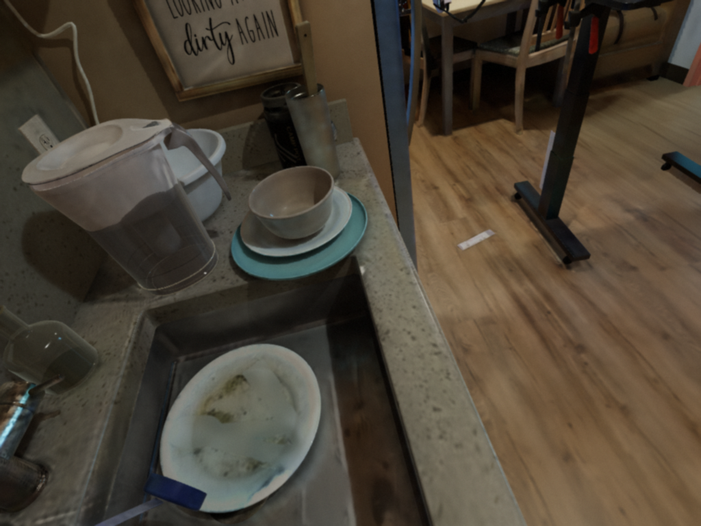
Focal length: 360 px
How far into the scene is the bowl located at <306, 195>, counting from the camera?
about 73.9 centimetres

Which one is more distant from the lens: the tumbler located at <315, 138> or the filter jug located at <181, 251>?
the tumbler

I'd like to know how much farther the surface at <183, 121> is than the wooden turner located at <310, 73> from where the camera is.
about 20.6 centimetres

What's the distance to the plate located at <239, 403> from the camera position?
about 64.0 centimetres

What's the depth of the surface at <690, 396> in this frame?
about 115.7 centimetres

Depth estimate for the surface at <452, 340>, please.
about 145.5 centimetres

Determine the distance from the tumbler located at <315, 138> to the wooden turner located at <310, 73>.
about 12.4 centimetres

the surface at <437, 42> further than 600 centimetres from cam
Write 1 for yes and 0 for no.
0

